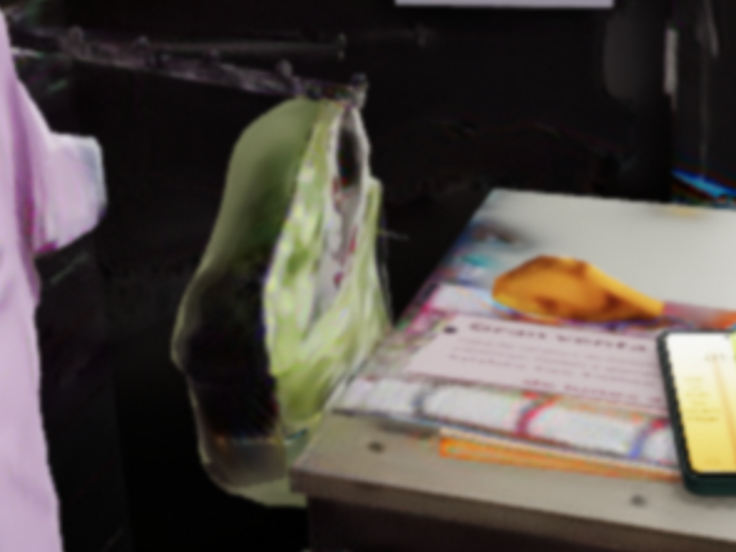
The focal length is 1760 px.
(1) Estimate, in the real 3D scene, the distance from the smartphone near (734, 394) to the green bag near (297, 309). Report lengths in cm.
Solution: 25.1 cm
(2) distance the spot at pixel (568, 284) and the spot at pixel (570, 441)
Report lengths in cm.
Solution: 16.4 cm
(3) How far from the spot at pixel (662, 344) is the spot at pixel (550, 349)? Report lengths in cm.
Solution: 6.8 cm
